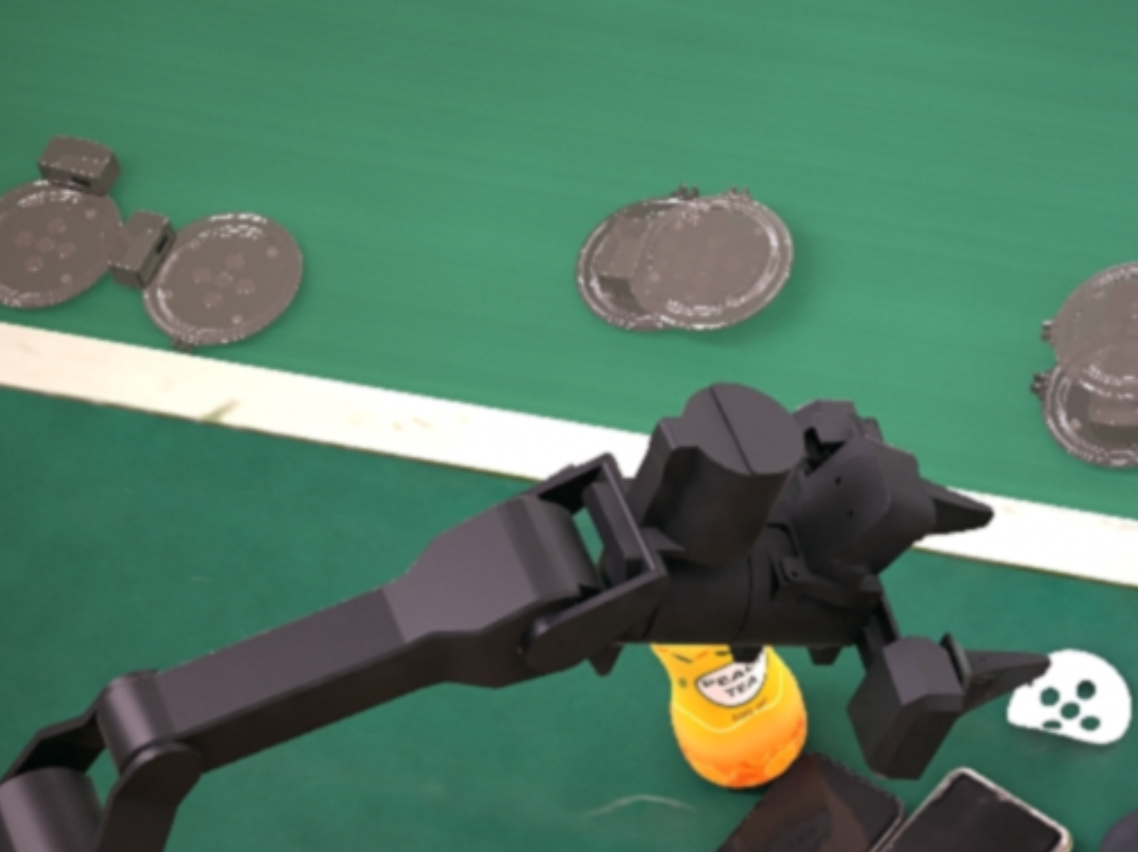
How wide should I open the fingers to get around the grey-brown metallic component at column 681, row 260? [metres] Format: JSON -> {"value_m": 0.11}
